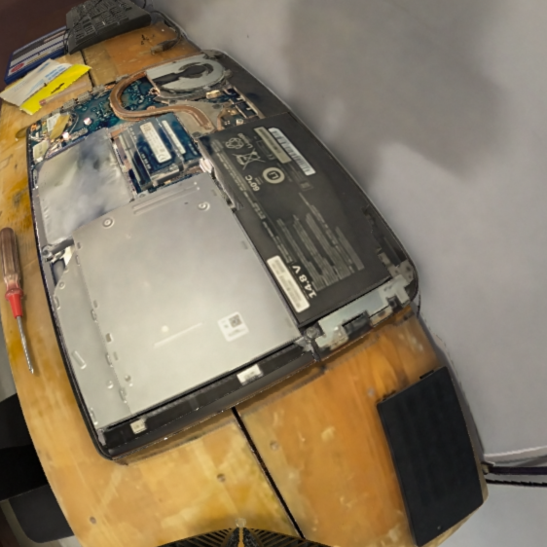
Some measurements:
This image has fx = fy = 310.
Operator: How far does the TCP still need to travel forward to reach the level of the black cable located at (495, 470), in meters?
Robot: About 0.047 m.
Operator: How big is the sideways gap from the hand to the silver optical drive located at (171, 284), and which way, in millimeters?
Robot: 39 mm to the left.
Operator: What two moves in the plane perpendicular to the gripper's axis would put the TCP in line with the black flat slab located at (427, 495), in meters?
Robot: 0.123 m to the right, 0.033 m down.
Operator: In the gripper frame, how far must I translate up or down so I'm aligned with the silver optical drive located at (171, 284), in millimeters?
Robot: 103 mm up.
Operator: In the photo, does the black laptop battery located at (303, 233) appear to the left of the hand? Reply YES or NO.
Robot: NO.
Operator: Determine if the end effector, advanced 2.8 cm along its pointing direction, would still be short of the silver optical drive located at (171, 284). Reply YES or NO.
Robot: YES.
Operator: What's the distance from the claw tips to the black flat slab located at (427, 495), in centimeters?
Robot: About 13.6 cm.
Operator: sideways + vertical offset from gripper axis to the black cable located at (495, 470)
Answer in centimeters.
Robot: 18.8 cm to the right, 3.0 cm down.
